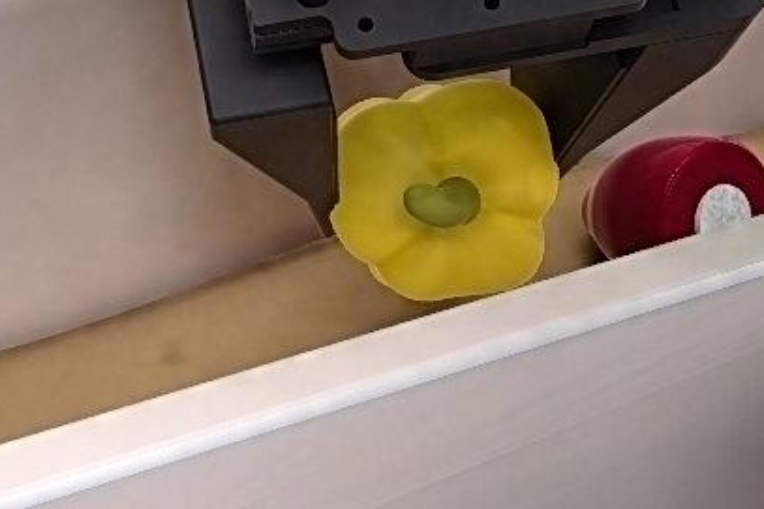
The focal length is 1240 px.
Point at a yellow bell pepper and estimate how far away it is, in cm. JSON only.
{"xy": [434, 171], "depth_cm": 25.2}
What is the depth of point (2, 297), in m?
0.34
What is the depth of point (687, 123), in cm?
38.7
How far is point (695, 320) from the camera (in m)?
0.19
